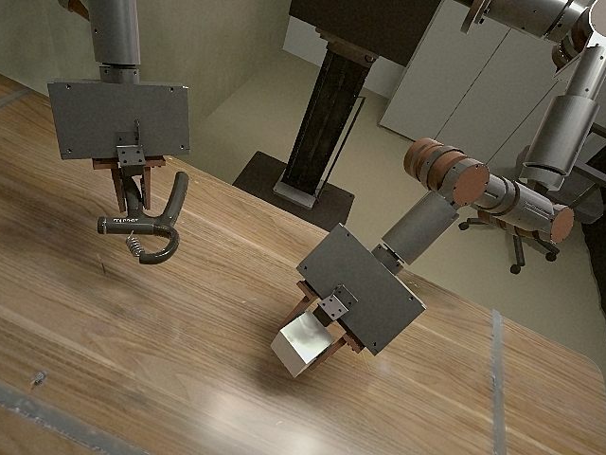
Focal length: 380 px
(1) What depth does the camera see the white block near column 298, row 355 at in cm? Round it.
Solution: 46 centimeters
(2) Is the black grip strengthener near column 136, row 220 out past 90 centimeters from the camera? Return a boolean.
Solution: False
(3) Along the viewing direction, how far away is pixel column 115, row 439 in cm? Round it.
Solution: 44 centimeters
(4) distance camera pixel column 544, row 364
(Unit: cm) Round it.
Solution: 70 centimeters
(5) Please report the distance between the lens and pixel column 328, row 199. (Unit: cm) Round it.
Solution: 157 centimeters
(6) Is pixel column 385, row 17 at less than 32 centimeters from the camera? Return a boolean.
Solution: False
